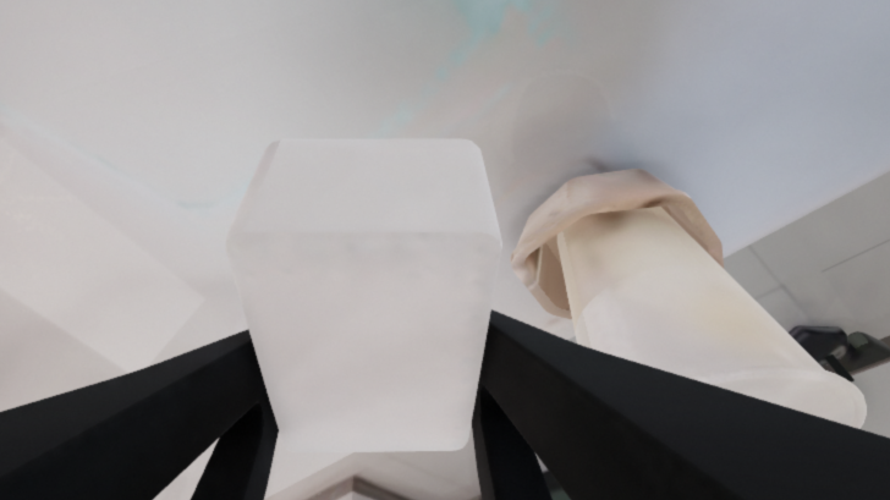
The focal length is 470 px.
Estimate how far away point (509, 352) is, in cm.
5.4
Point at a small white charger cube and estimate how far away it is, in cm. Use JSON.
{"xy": [408, 281], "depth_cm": 5.7}
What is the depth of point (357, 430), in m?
0.080
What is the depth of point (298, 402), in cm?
7.4
